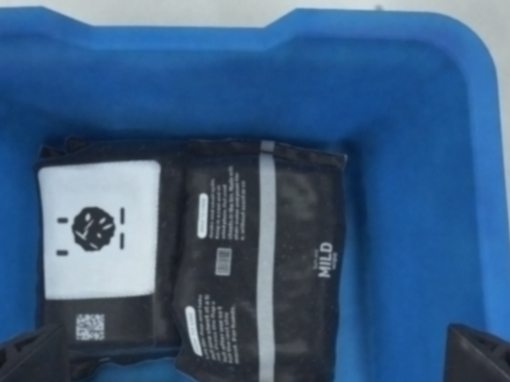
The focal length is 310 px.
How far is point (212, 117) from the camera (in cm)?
16.1
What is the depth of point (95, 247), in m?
0.147
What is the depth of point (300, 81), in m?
0.134
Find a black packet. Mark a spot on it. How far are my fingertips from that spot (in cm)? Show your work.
Where the fingertips would meet: pixel (258, 342), depth ≈ 8.0 cm
Black packet: pixel (273, 288), depth ≈ 14.6 cm
Ahead = object depth − fingertip depth = 14.6 − 8.0 = 6.6 cm
Right of the fingertips ≈ 0.6 cm
Down from the fingertips ≈ 0.6 cm
Straight-line distance = √(ahead² + right² + down²) = √(6.6² + 0.6² + 0.6²) = 6.7 cm
